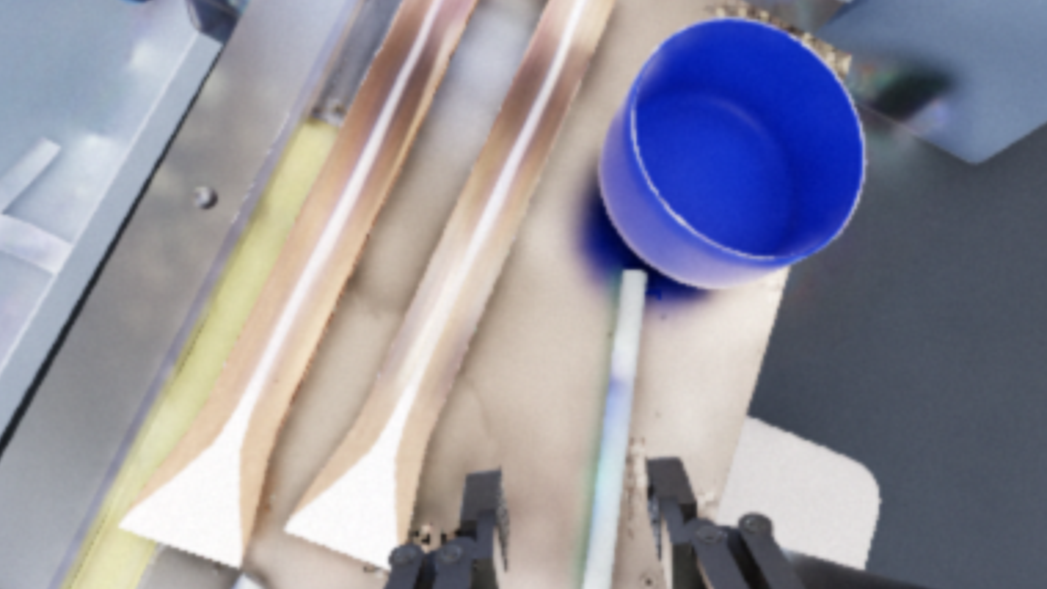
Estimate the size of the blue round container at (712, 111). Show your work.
Physical size ≈ 12.7 cm
Edges: (659, 272), (809, 47)
Size in the image = √((809 - 659)² + (272 - 47)²) = 270 px
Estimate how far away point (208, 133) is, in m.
0.332
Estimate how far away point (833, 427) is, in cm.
132.4
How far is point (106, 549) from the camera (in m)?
0.304
